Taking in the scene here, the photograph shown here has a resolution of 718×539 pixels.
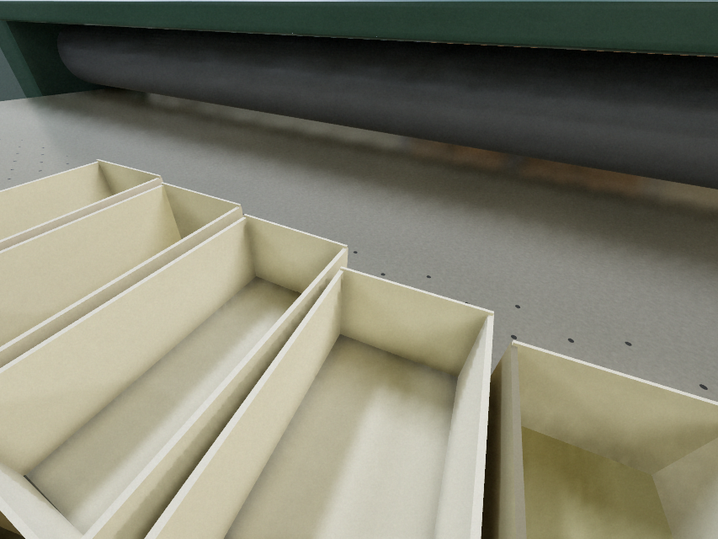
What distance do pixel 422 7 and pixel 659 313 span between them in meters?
0.443

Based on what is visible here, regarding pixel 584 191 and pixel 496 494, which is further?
pixel 584 191

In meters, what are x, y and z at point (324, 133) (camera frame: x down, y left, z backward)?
(-0.332, 0.089, -0.747)

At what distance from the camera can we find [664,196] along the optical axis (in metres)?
0.552

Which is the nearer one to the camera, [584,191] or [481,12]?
[481,12]

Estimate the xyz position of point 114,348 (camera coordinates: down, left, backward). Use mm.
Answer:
(38, 118, -138)

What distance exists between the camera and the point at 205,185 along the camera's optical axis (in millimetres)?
472

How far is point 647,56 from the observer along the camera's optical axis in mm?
487

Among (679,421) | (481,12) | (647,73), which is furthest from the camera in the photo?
(647,73)

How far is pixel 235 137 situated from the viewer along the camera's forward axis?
0.681 m

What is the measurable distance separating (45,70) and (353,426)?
1475 mm

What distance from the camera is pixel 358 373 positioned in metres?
0.172

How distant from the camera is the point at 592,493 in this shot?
0.448ft

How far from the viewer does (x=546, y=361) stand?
0.130 meters

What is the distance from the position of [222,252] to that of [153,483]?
0.422ft

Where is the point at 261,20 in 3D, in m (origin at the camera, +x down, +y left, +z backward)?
(-0.413, 0.165, -0.500)

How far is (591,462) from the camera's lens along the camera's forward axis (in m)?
0.147

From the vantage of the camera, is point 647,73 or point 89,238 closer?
point 89,238

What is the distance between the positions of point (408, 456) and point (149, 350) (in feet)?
0.467

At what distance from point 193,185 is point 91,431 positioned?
419 mm

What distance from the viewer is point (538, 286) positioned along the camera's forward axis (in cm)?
33.4

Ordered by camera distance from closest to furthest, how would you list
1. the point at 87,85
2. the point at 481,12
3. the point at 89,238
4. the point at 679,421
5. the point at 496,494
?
the point at 496,494 < the point at 679,421 < the point at 89,238 < the point at 481,12 < the point at 87,85

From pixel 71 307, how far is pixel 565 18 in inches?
20.50
